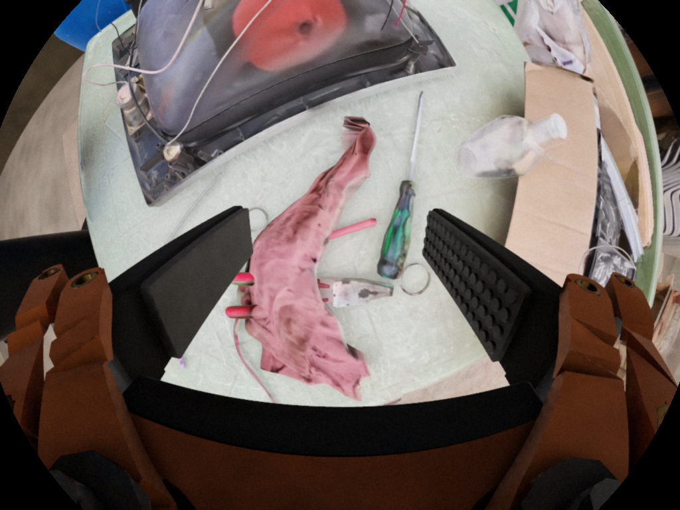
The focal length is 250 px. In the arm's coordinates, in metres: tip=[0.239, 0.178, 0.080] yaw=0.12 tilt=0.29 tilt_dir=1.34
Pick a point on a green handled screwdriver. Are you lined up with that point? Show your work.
Green handled screwdriver: pixel (398, 252)
Going straight down, the gripper lands at: (322, 221)
Gap right in the picture: about 0.085 m
Gap up in the picture: about -0.033 m
Picture right, in the arm's axes = (cos(yaw), sin(yaw)) = (cos(0.12), sin(0.12)) = (0.993, 0.120)
Picture up, in the arm's axes = (-sin(yaw), cos(yaw)) = (-0.120, 0.993)
Move = gap right * picture right + gap up * picture up = 0.085 * (0.993, 0.120) + (-0.033) * (-0.120, 0.993) = (0.088, -0.023) m
New position = tip + move = (0.239, 0.178) + (0.088, -0.023) = (0.327, 0.155) m
Distance to move = sqrt(0.088^2 + (-0.023)^2) = 0.091 m
Lined up (within 0.02 m)? 0.091 >= 0.02, so no
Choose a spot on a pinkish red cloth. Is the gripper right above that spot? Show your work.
Pinkish red cloth: pixel (321, 349)
Going straight down, the gripper lands at: (322, 221)
Gap right in the picture: about -0.001 m
Gap up in the picture: about -0.152 m
Picture right, in the arm's axes = (cos(yaw), sin(yaw)) = (cos(0.12), sin(0.12)) = (0.993, 0.120)
Picture up, in the arm's axes = (-sin(yaw), cos(yaw)) = (-0.120, 0.993)
Move = gap right * picture right + gap up * picture up = -0.001 * (0.993, 0.120) + (-0.152) * (-0.120, 0.993) = (0.017, -0.151) m
New position = tip + move = (0.239, 0.178) + (0.017, -0.151) = (0.256, 0.027) m
Distance to move = sqrt(0.017^2 + (-0.151)^2) = 0.152 m
Lined up (within 0.02 m)? 0.152 >= 0.02, so no
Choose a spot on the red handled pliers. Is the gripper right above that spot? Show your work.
Red handled pliers: pixel (329, 293)
Going straight down, the gripper lands at: (322, 221)
Gap right in the picture: about 0.009 m
Gap up in the picture: about -0.085 m
Picture right, in the arm's axes = (cos(yaw), sin(yaw)) = (cos(0.12), sin(0.12)) = (0.993, 0.120)
Picture up, in the arm's axes = (-sin(yaw), cos(yaw)) = (-0.120, 0.993)
Move = gap right * picture right + gap up * picture up = 0.009 * (0.993, 0.120) + (-0.085) * (-0.120, 0.993) = (0.019, -0.083) m
New position = tip + move = (0.239, 0.178) + (0.019, -0.083) = (0.258, 0.095) m
Distance to move = sqrt(0.019^2 + (-0.083)^2) = 0.085 m
Lined up (within 0.02 m)? 0.085 >= 0.02, so no
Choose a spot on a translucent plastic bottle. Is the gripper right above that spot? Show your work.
Translucent plastic bottle: pixel (492, 152)
Going straight down, the gripper lands at: (322, 221)
Gap right in the picture: about 0.167 m
Gap up in the picture: about 0.080 m
Picture right, in the arm's axes = (cos(yaw), sin(yaw)) = (cos(0.12), sin(0.12)) = (0.993, 0.120)
Picture up, in the arm's axes = (-sin(yaw), cos(yaw)) = (-0.120, 0.993)
Move = gap right * picture right + gap up * picture up = 0.167 * (0.993, 0.120) + 0.080 * (-0.120, 0.993) = (0.156, 0.099) m
New position = tip + move = (0.239, 0.178) + (0.156, 0.099) = (0.395, 0.277) m
Distance to move = sqrt(0.156^2 + 0.099^2) = 0.185 m
Lined up (within 0.02 m)? 0.185 >= 0.02, so no
